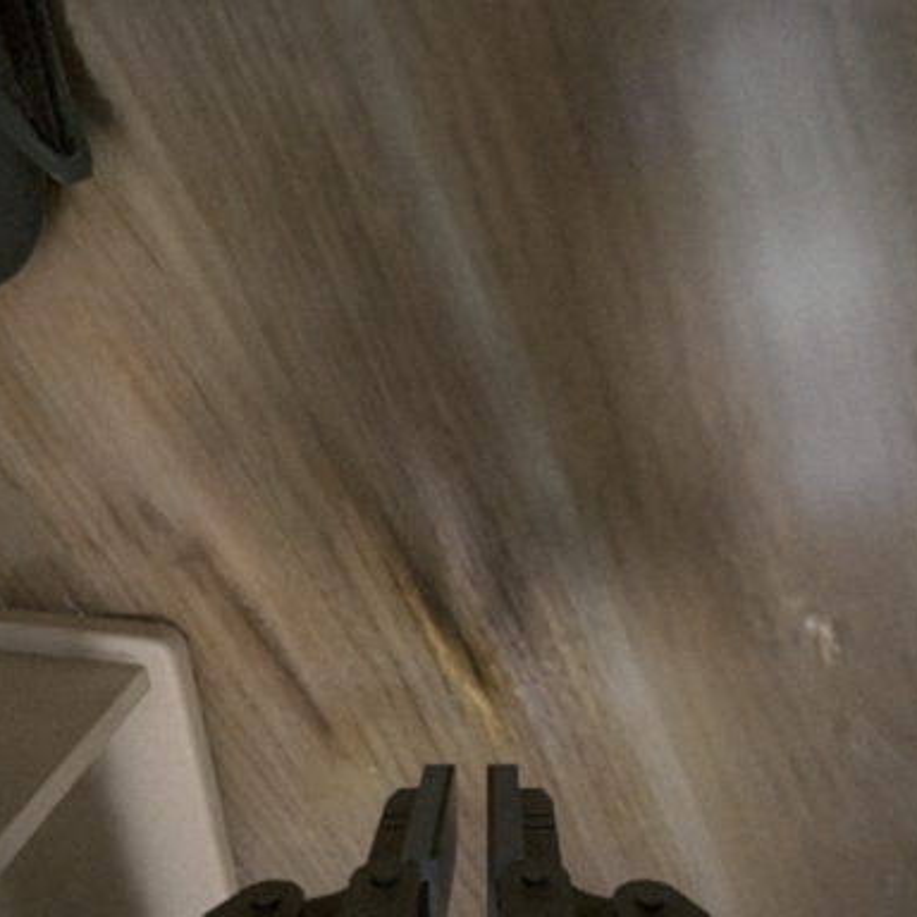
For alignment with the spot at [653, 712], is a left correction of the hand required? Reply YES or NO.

NO

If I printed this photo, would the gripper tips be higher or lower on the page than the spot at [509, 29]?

lower

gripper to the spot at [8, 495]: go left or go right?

left

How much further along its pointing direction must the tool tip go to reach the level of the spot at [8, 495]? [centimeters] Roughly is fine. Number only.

6

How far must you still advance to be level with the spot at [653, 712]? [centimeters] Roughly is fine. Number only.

5

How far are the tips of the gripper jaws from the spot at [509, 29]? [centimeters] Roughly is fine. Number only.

16

